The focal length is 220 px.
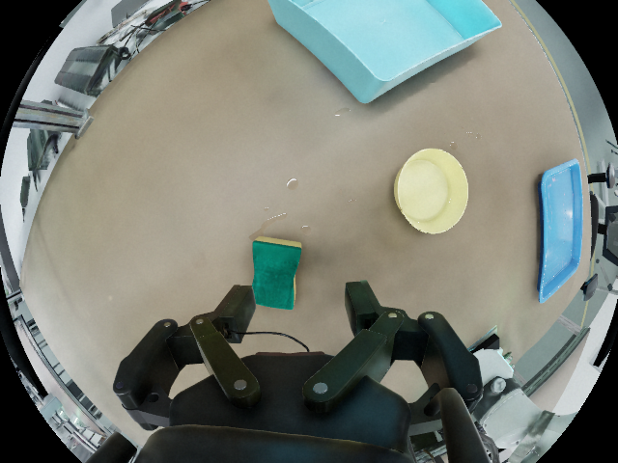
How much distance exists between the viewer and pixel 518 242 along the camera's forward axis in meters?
0.327

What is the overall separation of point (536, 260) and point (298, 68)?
649 mm

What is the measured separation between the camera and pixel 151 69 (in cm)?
27.4

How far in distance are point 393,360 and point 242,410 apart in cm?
7.9

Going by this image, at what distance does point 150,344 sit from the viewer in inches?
3.02

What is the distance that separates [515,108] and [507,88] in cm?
4.6

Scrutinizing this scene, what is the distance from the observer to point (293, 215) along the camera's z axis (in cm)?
32.5

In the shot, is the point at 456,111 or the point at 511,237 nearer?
the point at 456,111

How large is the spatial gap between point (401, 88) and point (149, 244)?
0.511 meters

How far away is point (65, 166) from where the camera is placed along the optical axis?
0.307m

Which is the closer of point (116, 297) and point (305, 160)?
point (305, 160)

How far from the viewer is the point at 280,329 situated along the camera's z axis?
364 mm

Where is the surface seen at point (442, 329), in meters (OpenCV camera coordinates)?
(0.061, 0.044, 0.082)

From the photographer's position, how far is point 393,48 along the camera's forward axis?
0.866ft

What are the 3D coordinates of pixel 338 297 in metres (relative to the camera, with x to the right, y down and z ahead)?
(0.048, 0.107, 0.350)

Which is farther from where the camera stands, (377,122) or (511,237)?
(511,237)

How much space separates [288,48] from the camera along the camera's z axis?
273 millimetres
